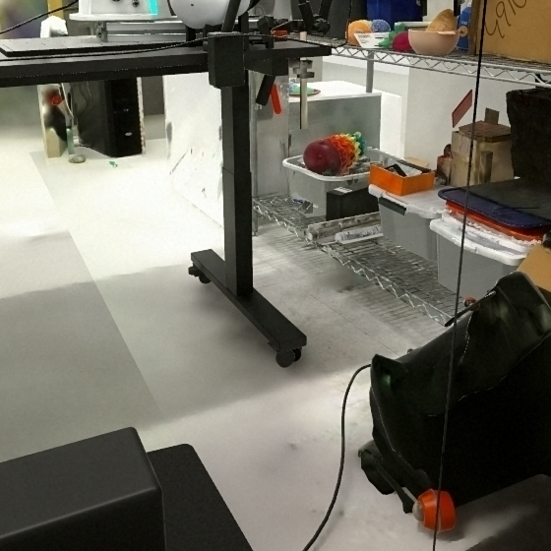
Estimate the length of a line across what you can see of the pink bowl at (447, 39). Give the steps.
Physical size ≈ 11.0 cm
Opposite edges: (409, 41), (457, 41)
Size in pixels = 457 - 409 = 48 px
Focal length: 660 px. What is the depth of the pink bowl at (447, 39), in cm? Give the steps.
Depth = focal length · physical size / size in pixels = 660 · 11.0 / 48 = 151.2 cm
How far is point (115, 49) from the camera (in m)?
1.337
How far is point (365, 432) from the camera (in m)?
1.386
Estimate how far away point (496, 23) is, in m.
1.461
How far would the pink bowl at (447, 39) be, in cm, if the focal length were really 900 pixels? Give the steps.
Depth = focal length · physical size / size in pixels = 900 · 11.0 / 48 = 206.2 cm
